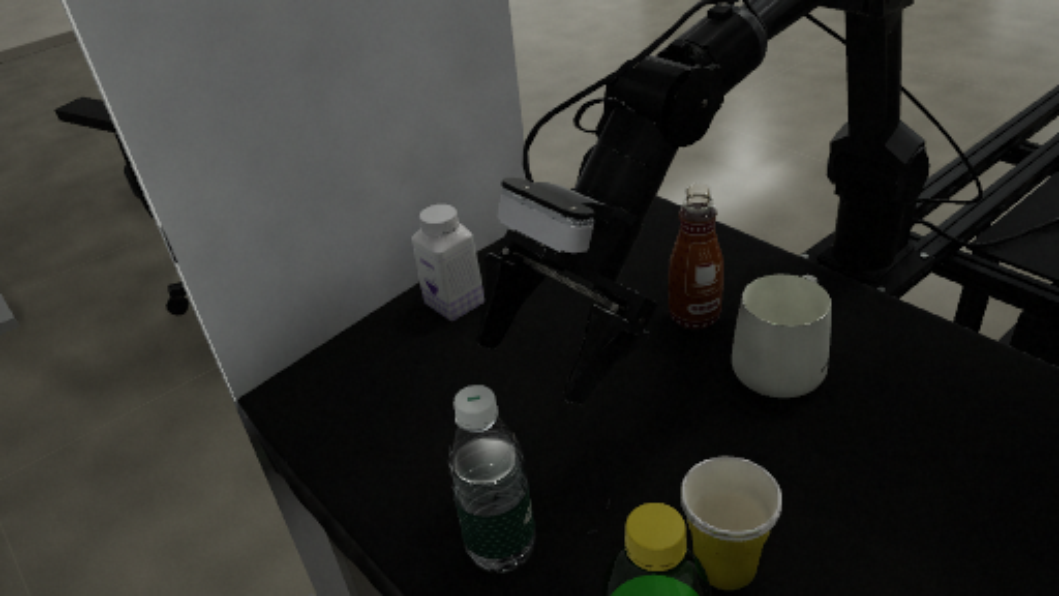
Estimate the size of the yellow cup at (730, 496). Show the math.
Actual size ≈ 7.4 cm
Edge pixels: (681, 496), (781, 496)
Size in the image = 781 - 681 = 100 px
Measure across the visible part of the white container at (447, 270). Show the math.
Actual size ≈ 6.8 cm
Edge pixels: (420, 277), (477, 266)
Size in the image = √((477 - 420)² + (277 - 266)²) = 58 px
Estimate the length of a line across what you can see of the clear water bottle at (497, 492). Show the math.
Actual size ≈ 5.8 cm
Edge pixels: (455, 499), (529, 488)
Size in the image = √((529 - 455)² + (499 - 488)²) = 75 px
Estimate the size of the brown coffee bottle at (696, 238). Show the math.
Actual size ≈ 16.1 cm
Edge pixels: (696, 182), (696, 329)
Size in the image = 329 - 182 = 147 px
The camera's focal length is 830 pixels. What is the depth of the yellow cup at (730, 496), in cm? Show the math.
Distance from the camera = focal length · actual size / size in the image = 830 · 7.4 / 100 = 61.4 cm
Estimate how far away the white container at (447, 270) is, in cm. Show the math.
Distance from the camera = focal length · actual size / size in the image = 830 · 6.8 / 58 = 97.3 cm
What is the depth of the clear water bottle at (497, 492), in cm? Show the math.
Distance from the camera = focal length · actual size / size in the image = 830 · 5.8 / 75 = 64.2 cm
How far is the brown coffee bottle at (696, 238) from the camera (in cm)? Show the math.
Distance from the camera = focal length · actual size / size in the image = 830 · 16.1 / 147 = 90.9 cm
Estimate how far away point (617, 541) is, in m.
0.706
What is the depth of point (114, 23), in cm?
67.1
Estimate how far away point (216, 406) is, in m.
2.013
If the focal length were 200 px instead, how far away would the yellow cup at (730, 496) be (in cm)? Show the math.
Distance from the camera = focal length · actual size / size in the image = 200 · 7.4 / 100 = 14.8 cm
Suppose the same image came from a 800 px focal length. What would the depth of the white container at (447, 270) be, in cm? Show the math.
Distance from the camera = focal length · actual size / size in the image = 800 · 6.8 / 58 = 93.8 cm
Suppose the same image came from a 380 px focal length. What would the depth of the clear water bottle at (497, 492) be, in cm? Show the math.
Distance from the camera = focal length · actual size / size in the image = 380 · 5.8 / 75 = 29.4 cm
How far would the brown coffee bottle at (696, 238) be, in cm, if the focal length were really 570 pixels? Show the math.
Distance from the camera = focal length · actual size / size in the image = 570 · 16.1 / 147 = 62.4 cm
